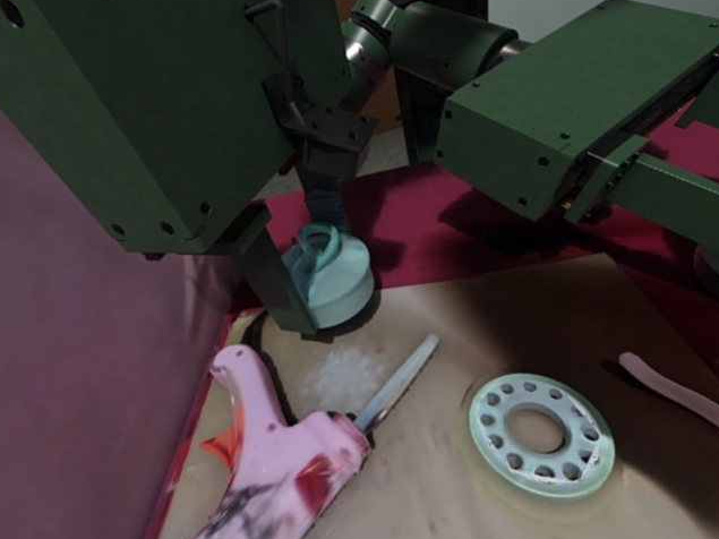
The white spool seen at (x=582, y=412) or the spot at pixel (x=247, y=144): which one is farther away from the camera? the white spool seen at (x=582, y=412)
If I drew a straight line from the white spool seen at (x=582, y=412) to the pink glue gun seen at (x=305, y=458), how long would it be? 121 millimeters
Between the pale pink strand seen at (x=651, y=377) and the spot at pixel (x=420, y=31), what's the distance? 244 millimeters
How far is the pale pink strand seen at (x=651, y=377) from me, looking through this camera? 157 millimeters
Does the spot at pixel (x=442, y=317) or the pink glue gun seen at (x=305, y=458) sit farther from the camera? the spot at pixel (x=442, y=317)
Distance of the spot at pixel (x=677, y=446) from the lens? 152 millimeters
